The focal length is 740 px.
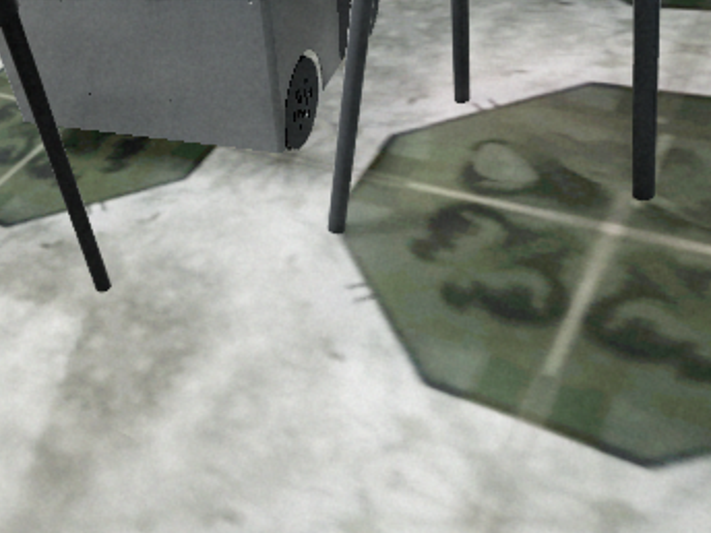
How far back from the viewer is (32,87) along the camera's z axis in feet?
2.459

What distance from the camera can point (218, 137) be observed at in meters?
1.100

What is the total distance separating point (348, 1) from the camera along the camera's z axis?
1.235m

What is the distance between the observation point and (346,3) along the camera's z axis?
4.026ft

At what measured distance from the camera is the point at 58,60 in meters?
1.074

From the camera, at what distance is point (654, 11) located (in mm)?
928

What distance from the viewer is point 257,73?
3.287 ft
